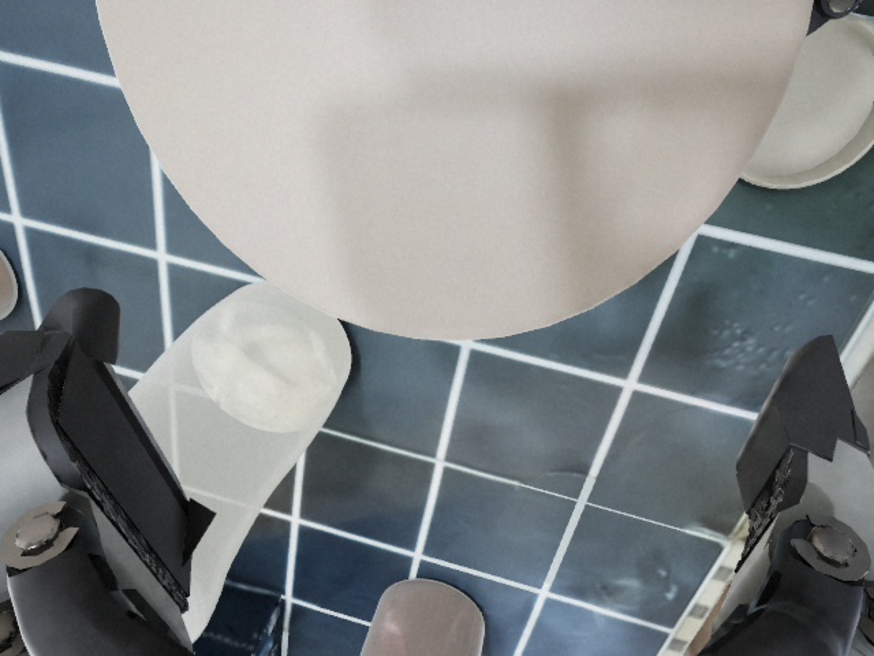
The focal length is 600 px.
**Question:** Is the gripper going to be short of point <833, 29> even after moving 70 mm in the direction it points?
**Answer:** yep

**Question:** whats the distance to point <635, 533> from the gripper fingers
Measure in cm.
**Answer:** 33.1

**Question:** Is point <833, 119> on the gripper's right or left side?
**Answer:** right

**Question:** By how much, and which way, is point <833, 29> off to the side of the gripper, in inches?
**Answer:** 6.3 to the right

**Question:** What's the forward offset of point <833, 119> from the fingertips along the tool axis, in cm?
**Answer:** 16.0

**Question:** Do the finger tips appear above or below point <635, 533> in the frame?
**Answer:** above

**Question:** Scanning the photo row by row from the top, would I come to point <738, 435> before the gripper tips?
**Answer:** nope

